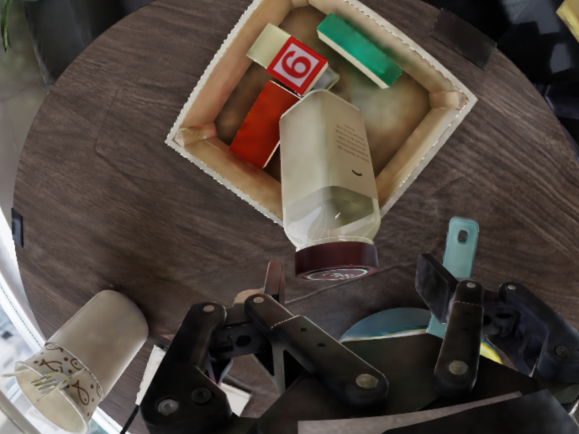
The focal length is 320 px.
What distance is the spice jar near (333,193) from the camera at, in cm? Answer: 14.9 cm
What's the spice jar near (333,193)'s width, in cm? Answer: 5.3 cm
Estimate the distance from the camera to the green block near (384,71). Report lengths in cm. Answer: 17.5 cm
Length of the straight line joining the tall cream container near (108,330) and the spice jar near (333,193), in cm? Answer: 25.6 cm
